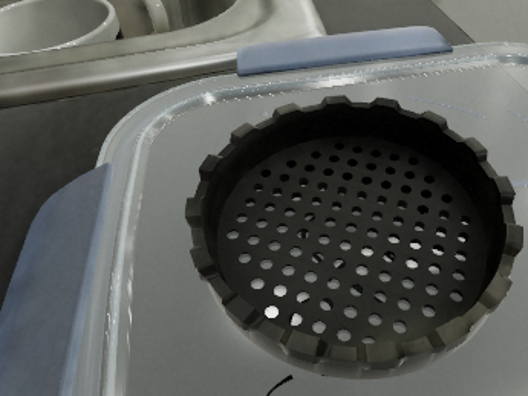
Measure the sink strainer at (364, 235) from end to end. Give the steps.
Actual span ≈ 6.9 cm
Endpoints: (194, 266), (512, 209)
Span in the image = √((512 − 194)² + (266 − 209)²) = 323 px
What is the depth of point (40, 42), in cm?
34.2
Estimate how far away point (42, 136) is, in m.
0.176
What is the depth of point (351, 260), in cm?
11.0
